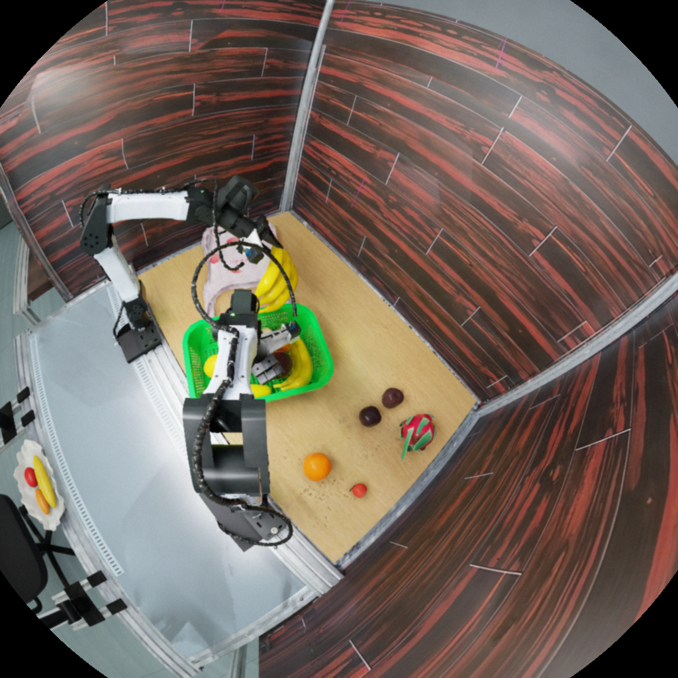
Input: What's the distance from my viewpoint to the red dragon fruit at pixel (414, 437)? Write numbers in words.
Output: six hundred ninety-two millimetres
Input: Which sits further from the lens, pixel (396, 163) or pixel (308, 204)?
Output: pixel (308, 204)
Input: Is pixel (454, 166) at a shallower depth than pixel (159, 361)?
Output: yes
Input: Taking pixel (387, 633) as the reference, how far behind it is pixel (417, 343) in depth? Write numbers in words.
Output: seven hundred four millimetres
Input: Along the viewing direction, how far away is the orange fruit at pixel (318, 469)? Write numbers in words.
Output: six hundred nineteen millimetres
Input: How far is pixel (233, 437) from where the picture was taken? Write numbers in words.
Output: six hundred seventy-one millimetres
